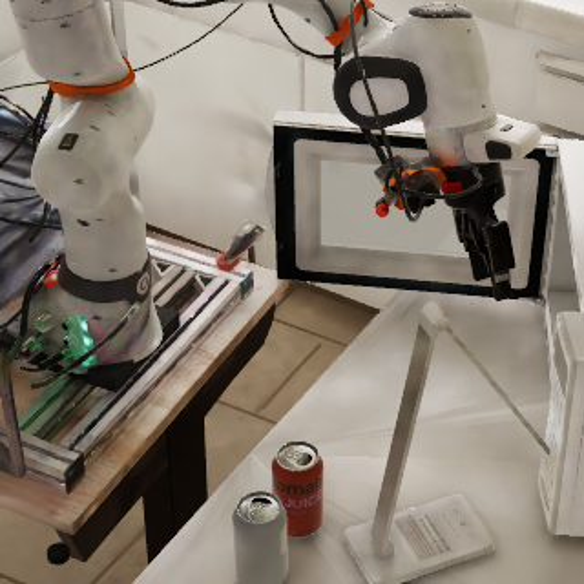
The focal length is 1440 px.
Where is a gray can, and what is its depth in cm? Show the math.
Position in the image: (252, 531)
Edge pixels: (233, 538), (286, 536)
Span in pixels = sqrt((286 - 233)^2 + (538 - 536)^2) = 53 px
Physical span: about 6.3 cm
Distance from the camera = focal length * physical span / span in pixels = 1440 * 6.3 / 53 = 171.2 cm
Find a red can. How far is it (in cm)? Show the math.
Position in the image: (302, 458)
Edge pixels: (297, 440), (297, 538)
Span in pixels = 538 - 440 = 98 px
Physical span: about 12.9 cm
Distance from the camera = focal length * physical span / span in pixels = 1440 * 12.9 / 98 = 189.6 cm
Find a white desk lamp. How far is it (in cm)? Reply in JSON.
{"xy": [387, 537], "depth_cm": 180.5}
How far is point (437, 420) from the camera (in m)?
2.07
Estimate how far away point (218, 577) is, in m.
1.81
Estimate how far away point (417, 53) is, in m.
1.61
